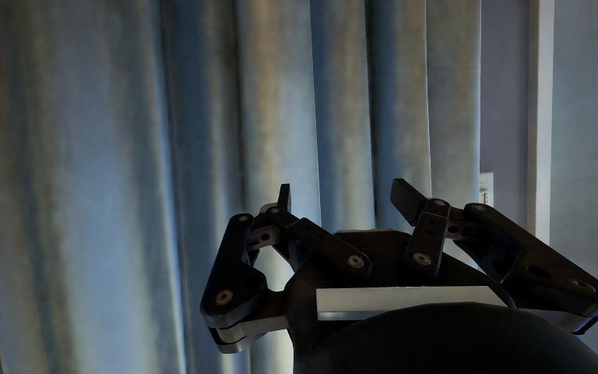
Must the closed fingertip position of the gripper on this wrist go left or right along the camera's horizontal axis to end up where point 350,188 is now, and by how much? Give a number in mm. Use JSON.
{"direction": "right", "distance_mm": 42}

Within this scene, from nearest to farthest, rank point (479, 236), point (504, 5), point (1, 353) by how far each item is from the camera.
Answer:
point (479, 236) → point (1, 353) → point (504, 5)

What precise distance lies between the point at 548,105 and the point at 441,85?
15.61 inches

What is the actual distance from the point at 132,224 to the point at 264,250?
0.552 feet

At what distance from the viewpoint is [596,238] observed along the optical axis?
0.830 metres

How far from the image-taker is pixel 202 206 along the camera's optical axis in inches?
11.42

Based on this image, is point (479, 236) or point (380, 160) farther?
point (380, 160)

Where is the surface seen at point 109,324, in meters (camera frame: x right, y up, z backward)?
(-0.225, -0.163, -0.221)

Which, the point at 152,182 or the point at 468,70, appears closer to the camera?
the point at 152,182

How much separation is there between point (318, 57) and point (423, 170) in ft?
0.755

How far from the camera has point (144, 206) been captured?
0.234 m

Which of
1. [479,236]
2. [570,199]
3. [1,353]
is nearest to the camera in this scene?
[479,236]

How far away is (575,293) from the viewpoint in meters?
0.062

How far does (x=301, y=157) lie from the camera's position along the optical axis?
23.3 centimetres

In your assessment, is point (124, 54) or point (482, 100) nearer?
point (124, 54)

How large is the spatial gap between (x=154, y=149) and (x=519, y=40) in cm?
72.9

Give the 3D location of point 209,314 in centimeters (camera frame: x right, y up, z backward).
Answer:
(-3.0, -4.2, -6.2)

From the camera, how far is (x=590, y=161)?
83.5cm

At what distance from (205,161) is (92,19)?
186mm

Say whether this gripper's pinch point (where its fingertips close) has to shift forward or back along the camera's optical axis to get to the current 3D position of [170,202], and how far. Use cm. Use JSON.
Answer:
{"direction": "forward", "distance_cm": 5.9}

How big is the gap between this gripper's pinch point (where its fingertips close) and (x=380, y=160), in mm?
200

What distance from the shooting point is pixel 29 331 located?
0.215 metres

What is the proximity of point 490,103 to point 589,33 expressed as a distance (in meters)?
1.070

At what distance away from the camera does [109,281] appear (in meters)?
0.221

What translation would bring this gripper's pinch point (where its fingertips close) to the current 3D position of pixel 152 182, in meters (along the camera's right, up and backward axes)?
(-0.212, 0.003, -0.055)

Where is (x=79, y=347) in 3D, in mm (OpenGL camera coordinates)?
(-241, -175, -205)

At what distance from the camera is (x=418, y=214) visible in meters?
0.124
